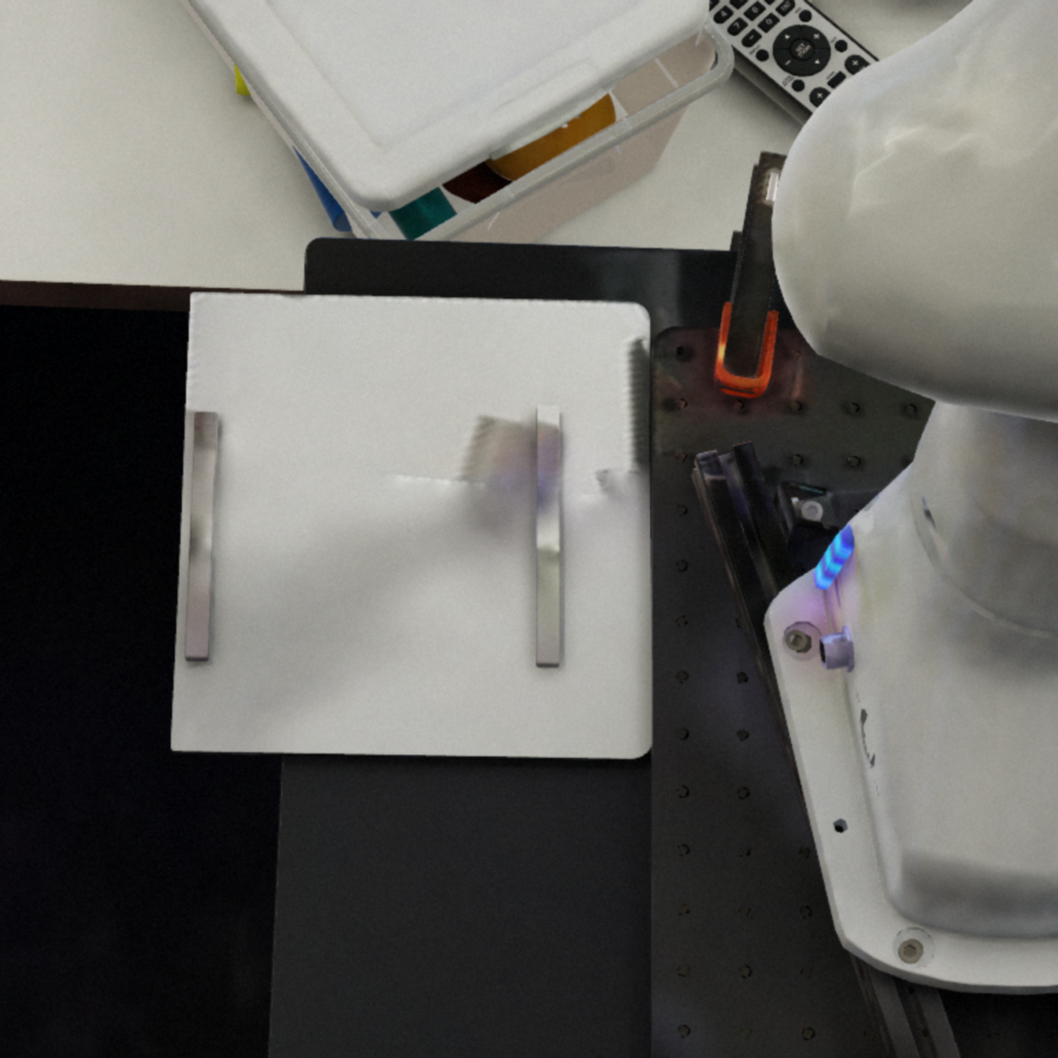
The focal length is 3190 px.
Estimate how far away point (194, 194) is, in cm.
160.6
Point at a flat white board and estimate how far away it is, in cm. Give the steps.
Pixel: (357, 524)
Edges: (181, 522), (650, 530)
Apparent span = √((650 - 181)² + (530 - 522)²) = 469 px
Actual span ≈ 20.2 cm
Depth = focal length × actual span / apparent span = 3190 × 20.2 / 469 = 137.4 cm
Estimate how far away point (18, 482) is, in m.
2.353
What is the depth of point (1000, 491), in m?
1.106
